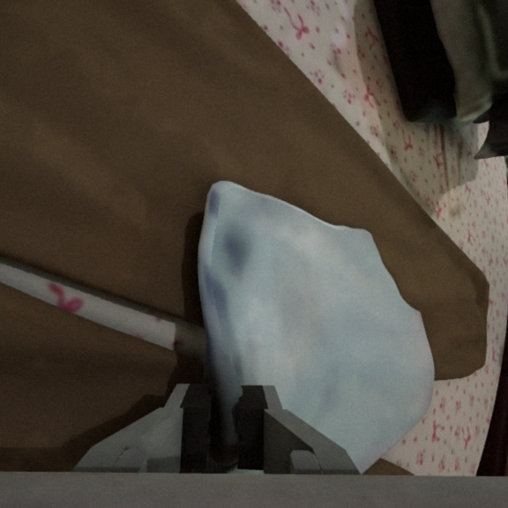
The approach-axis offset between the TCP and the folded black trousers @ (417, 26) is 11.0cm.
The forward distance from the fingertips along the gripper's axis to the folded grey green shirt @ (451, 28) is 9.5cm.
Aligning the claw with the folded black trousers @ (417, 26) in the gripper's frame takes 21.3cm right and 33.7cm up.
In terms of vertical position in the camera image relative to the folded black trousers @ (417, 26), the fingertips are further down.
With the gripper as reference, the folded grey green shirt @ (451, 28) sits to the right.
